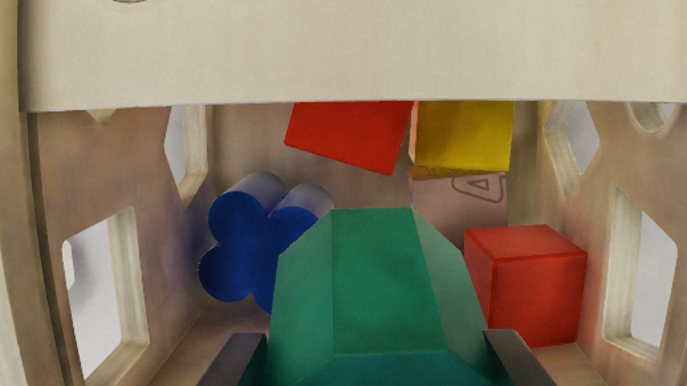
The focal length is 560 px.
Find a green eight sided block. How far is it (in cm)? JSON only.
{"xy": [417, 366], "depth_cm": 7.3}
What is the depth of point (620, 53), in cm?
8.0
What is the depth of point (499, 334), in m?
0.085
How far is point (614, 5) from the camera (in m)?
0.079
